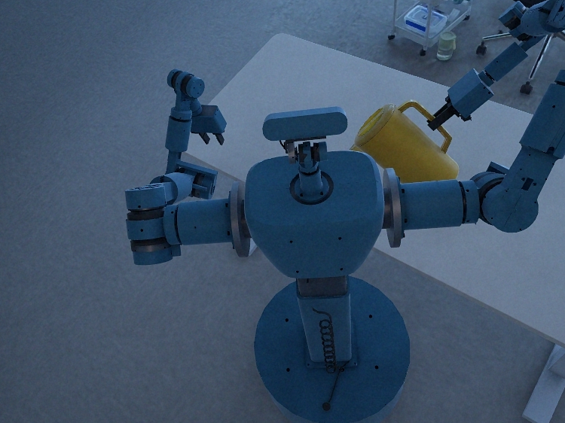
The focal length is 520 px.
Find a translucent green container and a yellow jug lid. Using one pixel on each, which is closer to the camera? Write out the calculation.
Translucent green container: pixel (444, 50), depth ≈ 287.9 cm
Yellow jug lid: pixel (384, 115), depth ≈ 135.9 cm
Comparison: 135.9 < 287.9
Answer: yellow jug lid
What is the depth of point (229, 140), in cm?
188.8
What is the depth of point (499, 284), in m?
1.42
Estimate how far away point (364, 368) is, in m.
1.81
